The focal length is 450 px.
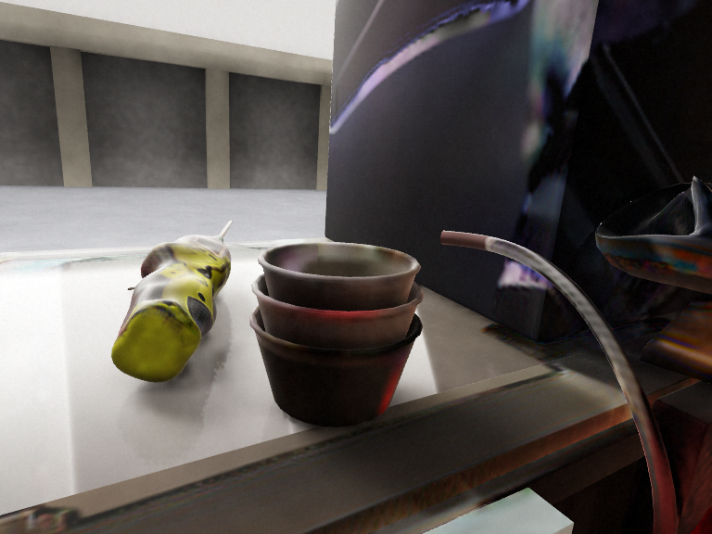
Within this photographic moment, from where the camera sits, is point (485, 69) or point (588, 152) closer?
point (588, 152)

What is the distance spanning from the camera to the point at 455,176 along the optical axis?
1.326 feet

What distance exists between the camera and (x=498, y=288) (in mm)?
366

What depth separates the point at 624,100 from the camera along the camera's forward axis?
0.311 meters

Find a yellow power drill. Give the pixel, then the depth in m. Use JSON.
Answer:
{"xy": [187, 266], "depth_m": 0.316}

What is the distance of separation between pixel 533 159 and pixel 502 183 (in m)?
0.034

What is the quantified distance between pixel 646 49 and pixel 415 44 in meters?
0.209

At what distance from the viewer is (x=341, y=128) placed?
60.4cm

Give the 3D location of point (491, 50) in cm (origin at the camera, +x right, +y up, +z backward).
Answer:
(10.9, 17.3, -35.6)

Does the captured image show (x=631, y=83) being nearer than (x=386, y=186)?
Yes

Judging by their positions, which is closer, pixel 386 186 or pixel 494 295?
pixel 494 295

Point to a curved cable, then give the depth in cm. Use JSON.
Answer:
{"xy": [665, 489], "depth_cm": 23.4}

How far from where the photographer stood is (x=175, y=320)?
23.4 centimetres

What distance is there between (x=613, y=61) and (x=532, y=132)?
64mm

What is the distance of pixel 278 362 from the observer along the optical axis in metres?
0.209

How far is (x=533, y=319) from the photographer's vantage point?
336 mm

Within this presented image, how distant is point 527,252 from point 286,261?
0.171 m

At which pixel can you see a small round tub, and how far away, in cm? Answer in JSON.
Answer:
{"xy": [311, 400], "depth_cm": 21.2}

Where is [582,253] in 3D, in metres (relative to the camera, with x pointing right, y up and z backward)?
(0.170, 0.010, -0.333)

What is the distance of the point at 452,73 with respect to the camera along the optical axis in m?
0.399
